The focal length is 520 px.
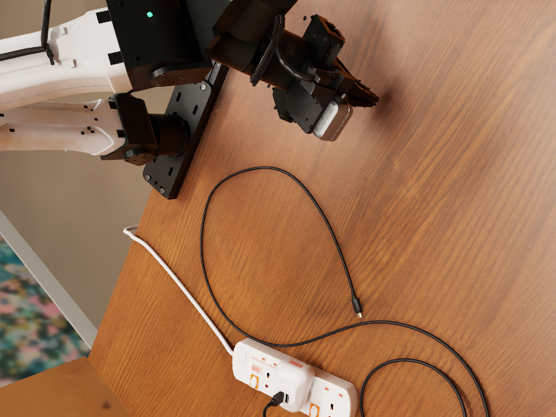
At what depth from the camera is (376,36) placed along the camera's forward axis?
637 mm

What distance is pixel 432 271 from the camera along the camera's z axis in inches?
24.68

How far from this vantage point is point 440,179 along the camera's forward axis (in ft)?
2.00

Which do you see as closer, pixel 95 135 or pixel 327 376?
pixel 95 135

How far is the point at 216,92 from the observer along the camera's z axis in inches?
31.06

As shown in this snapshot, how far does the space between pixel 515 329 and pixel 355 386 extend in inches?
9.05

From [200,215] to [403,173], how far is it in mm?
353

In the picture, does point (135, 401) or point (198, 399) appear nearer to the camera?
point (198, 399)

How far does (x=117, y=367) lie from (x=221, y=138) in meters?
0.52

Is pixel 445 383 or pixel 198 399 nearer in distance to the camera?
pixel 445 383

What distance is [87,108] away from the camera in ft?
2.11

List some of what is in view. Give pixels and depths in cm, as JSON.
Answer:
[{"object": "white charger plug", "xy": [294, 388], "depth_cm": 69.3}, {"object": "black usb charging cable", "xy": [321, 212], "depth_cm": 70.5}]

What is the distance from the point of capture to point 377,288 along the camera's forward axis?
0.67 m

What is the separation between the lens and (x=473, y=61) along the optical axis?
57.4 cm

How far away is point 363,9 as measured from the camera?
64.3cm

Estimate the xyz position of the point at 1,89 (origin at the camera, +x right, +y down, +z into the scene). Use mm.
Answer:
(-232, -100, 439)

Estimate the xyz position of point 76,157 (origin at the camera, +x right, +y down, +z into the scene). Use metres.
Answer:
(-0.883, -0.223, 2.296)

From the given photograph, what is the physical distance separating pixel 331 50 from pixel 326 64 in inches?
0.58
